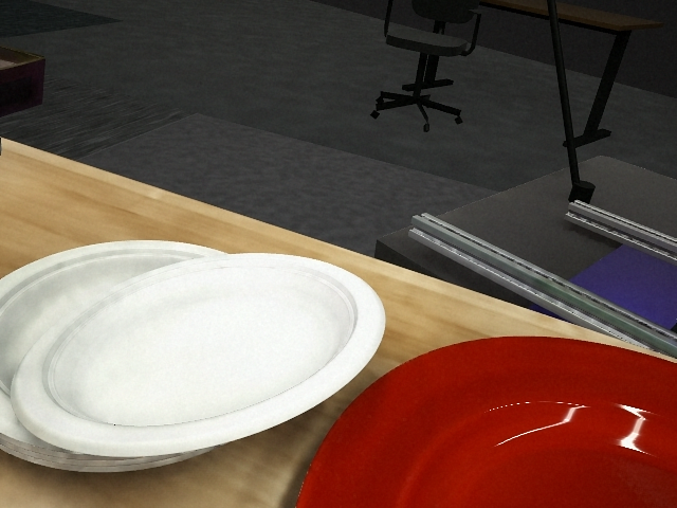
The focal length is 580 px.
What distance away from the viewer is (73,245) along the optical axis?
367 mm

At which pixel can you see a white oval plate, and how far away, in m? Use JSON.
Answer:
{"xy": [144, 360], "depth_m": 0.257}

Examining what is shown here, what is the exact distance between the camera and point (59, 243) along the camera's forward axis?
36.7 centimetres

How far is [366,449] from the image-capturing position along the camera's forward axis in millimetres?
224

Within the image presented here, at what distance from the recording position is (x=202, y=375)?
24.2 centimetres

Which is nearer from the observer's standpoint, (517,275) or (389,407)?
(389,407)

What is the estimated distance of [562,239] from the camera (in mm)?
790

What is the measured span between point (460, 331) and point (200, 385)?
0.161m

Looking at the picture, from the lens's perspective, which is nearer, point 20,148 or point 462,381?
point 462,381

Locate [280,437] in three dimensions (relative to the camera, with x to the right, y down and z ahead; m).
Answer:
(-0.025, 0.080, 0.253)

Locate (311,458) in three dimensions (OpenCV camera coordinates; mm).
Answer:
(-11, 86, 245)

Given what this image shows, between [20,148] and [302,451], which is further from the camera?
[20,148]

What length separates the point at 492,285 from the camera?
66.5 cm

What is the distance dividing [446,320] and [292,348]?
12.2 centimetres

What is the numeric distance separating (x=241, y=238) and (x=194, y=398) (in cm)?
18.4

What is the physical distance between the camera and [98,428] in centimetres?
19.5

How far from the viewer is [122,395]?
23.5cm

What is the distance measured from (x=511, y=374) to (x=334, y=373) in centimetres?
10.7
